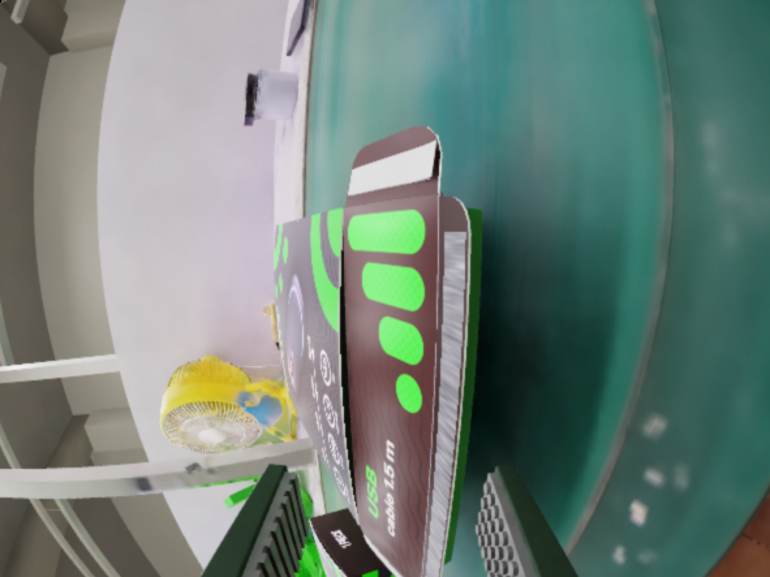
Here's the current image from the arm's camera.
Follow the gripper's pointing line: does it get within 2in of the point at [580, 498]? No
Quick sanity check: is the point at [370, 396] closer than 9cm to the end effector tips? Yes
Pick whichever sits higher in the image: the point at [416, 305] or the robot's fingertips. The point at [416, 305]
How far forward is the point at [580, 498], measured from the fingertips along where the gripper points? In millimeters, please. 19mm
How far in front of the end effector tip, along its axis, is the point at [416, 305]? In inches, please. 1.1in
